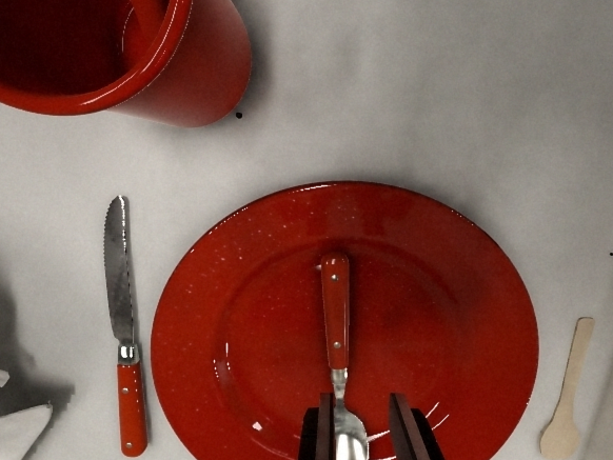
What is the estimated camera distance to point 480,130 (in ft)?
0.446

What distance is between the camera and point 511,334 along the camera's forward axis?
0.150 metres

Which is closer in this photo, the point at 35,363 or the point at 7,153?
the point at 7,153

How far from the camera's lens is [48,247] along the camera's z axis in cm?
19.0

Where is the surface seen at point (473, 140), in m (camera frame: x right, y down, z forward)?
(0.107, -0.058, 0.138)

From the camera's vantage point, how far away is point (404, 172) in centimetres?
14.8

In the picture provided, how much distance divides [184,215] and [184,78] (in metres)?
0.096

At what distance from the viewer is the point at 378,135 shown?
14.4 centimetres

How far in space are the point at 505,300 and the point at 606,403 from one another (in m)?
0.144

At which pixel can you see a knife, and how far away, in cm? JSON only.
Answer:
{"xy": [131, 419], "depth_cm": 21.2}

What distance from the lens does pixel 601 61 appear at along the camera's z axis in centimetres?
11.8

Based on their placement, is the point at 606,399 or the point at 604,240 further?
the point at 606,399

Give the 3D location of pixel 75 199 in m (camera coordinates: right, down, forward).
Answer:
(-0.151, -0.023, 0.178)

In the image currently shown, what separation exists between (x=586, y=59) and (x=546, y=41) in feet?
0.090

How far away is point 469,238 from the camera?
0.134 metres

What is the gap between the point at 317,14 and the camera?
0.427ft

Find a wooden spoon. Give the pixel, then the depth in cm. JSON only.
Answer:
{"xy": [561, 427], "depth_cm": 18.7}

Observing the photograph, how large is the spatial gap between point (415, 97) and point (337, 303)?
0.141 m

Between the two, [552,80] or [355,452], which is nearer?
[552,80]
